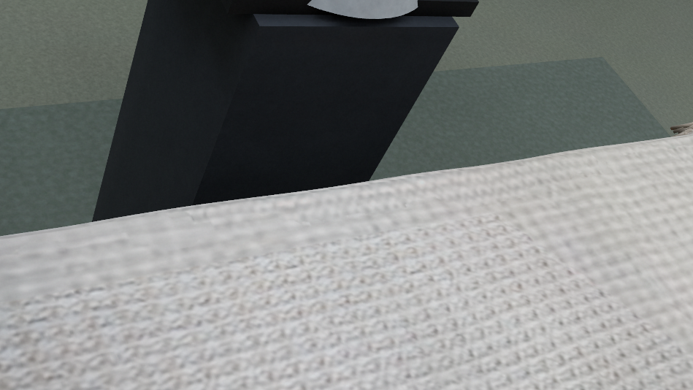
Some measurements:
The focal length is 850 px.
**Question:** At what distance from the camera does the surface at x=510, y=236 appear?
A: 732 mm B: 423 mm
**Answer:** B

**Question:** Give me the depth of the surface at x=571, y=171.
A: 475 mm B: 262 mm
**Answer:** A

**Question:** How much is the distance from the surface at x=599, y=253 to the surface at x=571, y=171?
A: 34 mm B: 56 mm
**Answer:** B

**Question:** the surface at x=76, y=184 or the surface at x=105, y=33 nearer to camera
A: the surface at x=76, y=184 B: the surface at x=105, y=33
**Answer:** A

